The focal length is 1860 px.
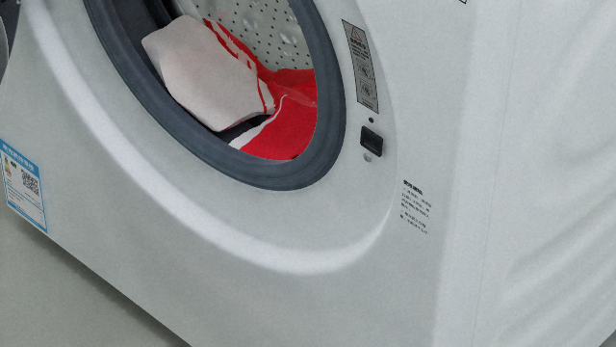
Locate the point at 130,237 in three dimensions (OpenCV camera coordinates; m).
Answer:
(-0.182, 0.066, 1.907)

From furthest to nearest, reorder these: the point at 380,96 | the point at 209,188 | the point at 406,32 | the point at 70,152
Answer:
the point at 70,152 → the point at 209,188 → the point at 380,96 → the point at 406,32

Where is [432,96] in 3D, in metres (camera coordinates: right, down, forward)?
(0.096, -0.059, 1.428)

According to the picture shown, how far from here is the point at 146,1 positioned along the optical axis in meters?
1.796

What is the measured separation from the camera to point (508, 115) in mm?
1479

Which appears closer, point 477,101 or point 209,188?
point 477,101

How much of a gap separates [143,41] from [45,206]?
30.7 centimetres

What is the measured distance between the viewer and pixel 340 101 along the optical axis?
154.7cm

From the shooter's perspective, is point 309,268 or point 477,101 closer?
point 477,101

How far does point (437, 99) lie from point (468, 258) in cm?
20.1

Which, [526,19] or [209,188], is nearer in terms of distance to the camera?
[526,19]

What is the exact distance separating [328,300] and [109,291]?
1.382 feet

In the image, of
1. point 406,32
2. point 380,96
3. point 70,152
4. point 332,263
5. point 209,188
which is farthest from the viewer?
point 70,152

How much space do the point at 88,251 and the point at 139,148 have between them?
0.694ft

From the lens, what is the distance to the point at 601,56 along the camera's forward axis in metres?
1.567

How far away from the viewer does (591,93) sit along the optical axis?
62.67 inches

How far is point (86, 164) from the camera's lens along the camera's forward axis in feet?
6.180

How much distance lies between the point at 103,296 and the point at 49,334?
0.077m

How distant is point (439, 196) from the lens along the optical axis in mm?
1490

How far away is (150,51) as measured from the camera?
1.781m

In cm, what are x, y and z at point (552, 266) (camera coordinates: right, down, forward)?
(23.0, 8.7, 174.9)

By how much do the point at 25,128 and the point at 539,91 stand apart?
2.129 feet

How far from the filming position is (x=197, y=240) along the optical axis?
1806 millimetres
